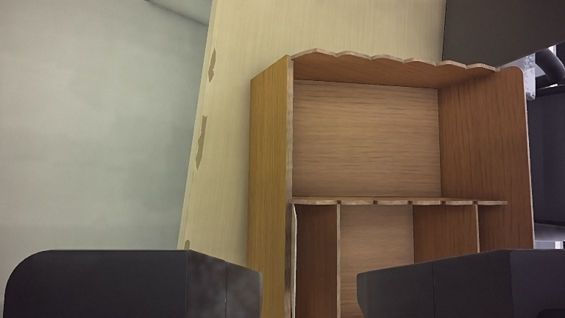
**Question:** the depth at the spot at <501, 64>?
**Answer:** 308 millimeters

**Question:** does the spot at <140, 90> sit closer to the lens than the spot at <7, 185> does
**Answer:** No

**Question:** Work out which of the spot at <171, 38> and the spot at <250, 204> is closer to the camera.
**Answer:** The spot at <250, 204>

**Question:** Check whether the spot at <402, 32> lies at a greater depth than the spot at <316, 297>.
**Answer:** Yes

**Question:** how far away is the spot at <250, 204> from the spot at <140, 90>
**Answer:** 194 millimeters

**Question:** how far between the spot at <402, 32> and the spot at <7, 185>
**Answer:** 438 millimeters

